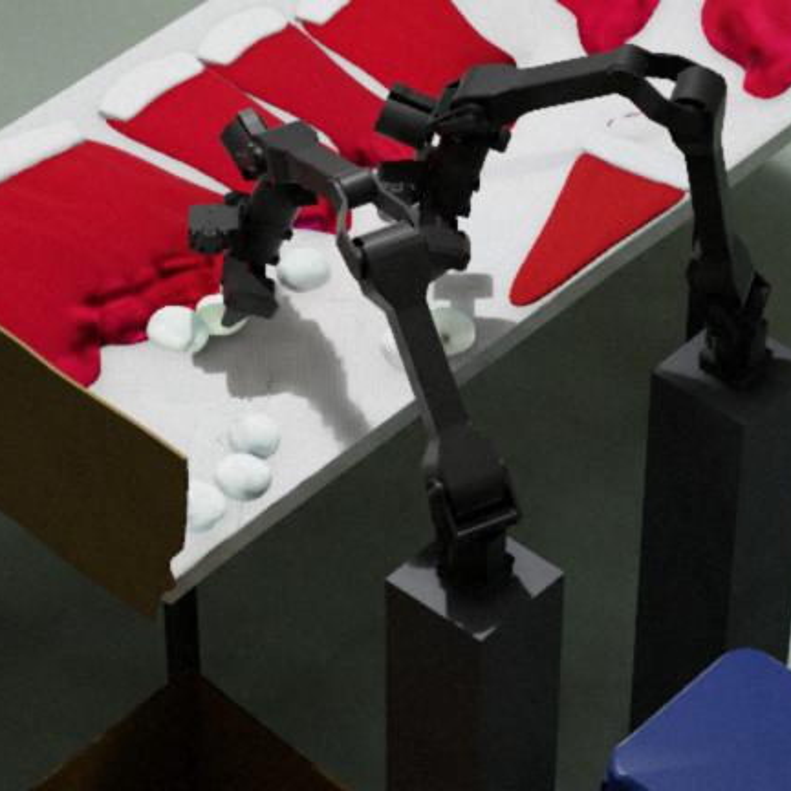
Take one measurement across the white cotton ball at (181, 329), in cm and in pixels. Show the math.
Actual span ~ 7.2 cm
Edge pixels: (146, 329), (208, 329)
Apparent span = 208 - 146 = 62 px
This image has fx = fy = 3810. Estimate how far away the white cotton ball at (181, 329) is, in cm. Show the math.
Distance from the camera = focal length * actual span / apparent span = 3810 * 7.2 / 62 = 442.5 cm
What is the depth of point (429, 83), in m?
4.822
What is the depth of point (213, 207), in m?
4.385
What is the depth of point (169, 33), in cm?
489.0
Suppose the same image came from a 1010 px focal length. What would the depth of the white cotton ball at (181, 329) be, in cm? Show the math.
Distance from the camera = focal length * actual span / apparent span = 1010 * 7.2 / 62 = 117.3 cm
